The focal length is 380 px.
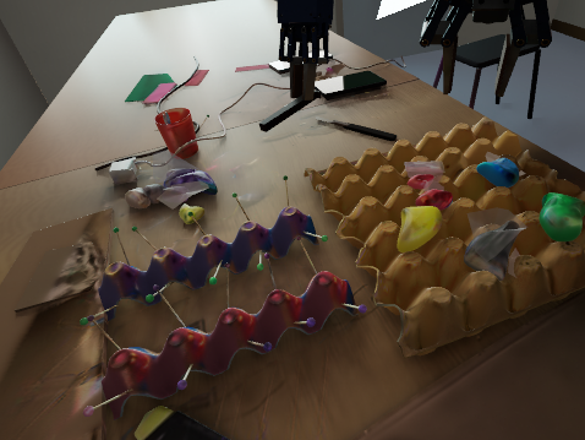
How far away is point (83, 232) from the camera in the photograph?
0.54 meters

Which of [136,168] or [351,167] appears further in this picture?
[136,168]

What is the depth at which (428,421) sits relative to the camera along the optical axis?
30.9 cm

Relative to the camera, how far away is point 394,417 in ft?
1.04

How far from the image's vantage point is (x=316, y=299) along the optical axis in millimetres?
379

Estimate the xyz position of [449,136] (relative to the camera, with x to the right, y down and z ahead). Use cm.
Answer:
(24.4, -13.1, 55.7)

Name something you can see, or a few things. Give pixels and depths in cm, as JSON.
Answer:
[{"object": "blue pouch", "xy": [499, 173], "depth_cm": 43.8}, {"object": "red cup", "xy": [180, 129], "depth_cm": 62.6}]

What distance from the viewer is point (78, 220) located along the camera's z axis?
0.56 metres

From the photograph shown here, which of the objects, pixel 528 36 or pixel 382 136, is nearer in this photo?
pixel 528 36

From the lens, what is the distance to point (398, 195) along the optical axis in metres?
0.46

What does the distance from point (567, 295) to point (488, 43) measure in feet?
5.80

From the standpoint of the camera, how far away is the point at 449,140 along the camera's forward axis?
1.824 ft

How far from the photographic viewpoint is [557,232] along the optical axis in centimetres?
35.9

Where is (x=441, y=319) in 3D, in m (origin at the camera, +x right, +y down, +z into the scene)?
(0.136, 0.086, 0.343)

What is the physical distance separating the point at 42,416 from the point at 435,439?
330mm

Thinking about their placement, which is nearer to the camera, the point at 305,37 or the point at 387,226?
the point at 387,226

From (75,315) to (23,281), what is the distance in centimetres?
10.5

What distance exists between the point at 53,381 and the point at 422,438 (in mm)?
331
